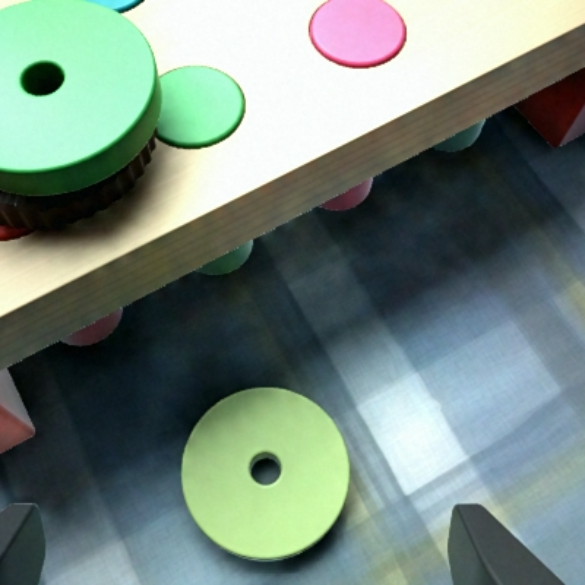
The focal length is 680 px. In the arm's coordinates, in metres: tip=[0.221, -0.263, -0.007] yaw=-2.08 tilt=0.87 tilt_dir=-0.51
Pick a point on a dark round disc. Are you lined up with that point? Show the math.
Dark round disc: at (43, 208)
Where the gripper would land, going straight down: (256, 553)
Gap right in the image: about -0.038 m
Gap up in the image: about 0.056 m
Image right, in the arm's axes = (cos(yaw), sin(yaw)) = (cos(-2.08), sin(-2.08)) = (-0.487, -0.873)
Image up, in the arm's axes = (-sin(yaw), cos(yaw)) = (0.873, -0.487)
Move = gap right * image right + gap up * image up = -0.038 * (-0.487, -0.873) + 0.056 * (0.873, -0.487) = (0.067, 0.006) m
Target = tip + move = (0.221, -0.263) + (0.067, 0.006) = (0.288, -0.257) m
Length of the move = sqrt(0.067^2 + 0.006^2) = 0.067 m
Lined up (within 0.02 m)? 0.067 >= 0.02, so no
